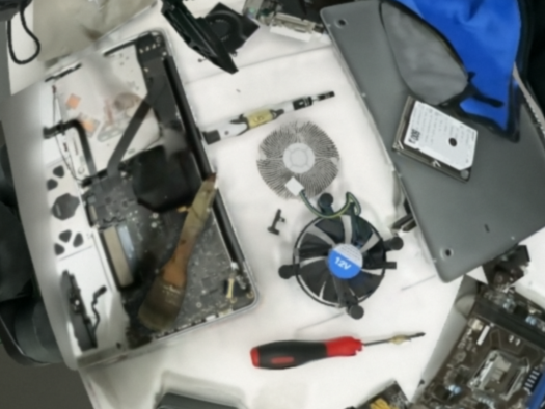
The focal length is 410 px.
- What's the z-distance of the black cpu cooler fan at column 339, row 279 from the camera? No need to be exact. Write numbers in words.
- thirty-nine centimetres
- please estimate depth for the gray laptop bottom cover at column 487, row 215
No need to be exact. Write numbers in words.
- forty-one centimetres
- i need the depth for the black motherboard at column 503, row 369
No need to be exact. Write numbers in words.
- forty-one centimetres
- Which one is less deep in the scene, the red handled screwdriver at column 301, row 355 or the spot at column 133, row 49?
- the red handled screwdriver at column 301, row 355
